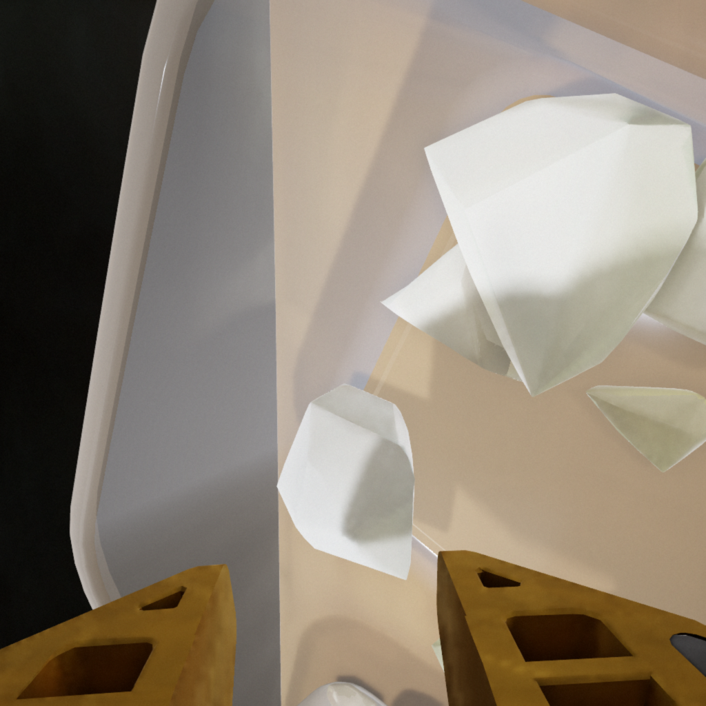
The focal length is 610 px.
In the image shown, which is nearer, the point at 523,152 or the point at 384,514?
the point at 523,152

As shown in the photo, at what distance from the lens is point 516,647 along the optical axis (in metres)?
0.062

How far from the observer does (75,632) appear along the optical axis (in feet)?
0.228

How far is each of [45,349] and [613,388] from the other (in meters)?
0.104

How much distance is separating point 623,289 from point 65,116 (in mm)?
98

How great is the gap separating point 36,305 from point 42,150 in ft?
0.091

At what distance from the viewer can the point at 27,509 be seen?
0.122 meters

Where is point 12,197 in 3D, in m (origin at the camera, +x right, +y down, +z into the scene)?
(-0.059, -0.027, 0.105)

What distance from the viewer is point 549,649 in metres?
0.072

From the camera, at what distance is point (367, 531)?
11.7 cm

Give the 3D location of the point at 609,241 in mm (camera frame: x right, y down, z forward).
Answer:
(34, -15, 81)

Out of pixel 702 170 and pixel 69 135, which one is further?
pixel 69 135

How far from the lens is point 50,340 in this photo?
0.117 m

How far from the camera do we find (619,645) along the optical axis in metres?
0.063

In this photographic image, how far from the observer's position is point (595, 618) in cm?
6.8

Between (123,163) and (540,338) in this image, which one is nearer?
(540,338)

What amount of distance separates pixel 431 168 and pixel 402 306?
0.029 metres

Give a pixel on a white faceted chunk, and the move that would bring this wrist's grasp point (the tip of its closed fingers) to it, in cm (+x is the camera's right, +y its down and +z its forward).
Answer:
(613, 173), offset (3.6, -5.7, -1.4)
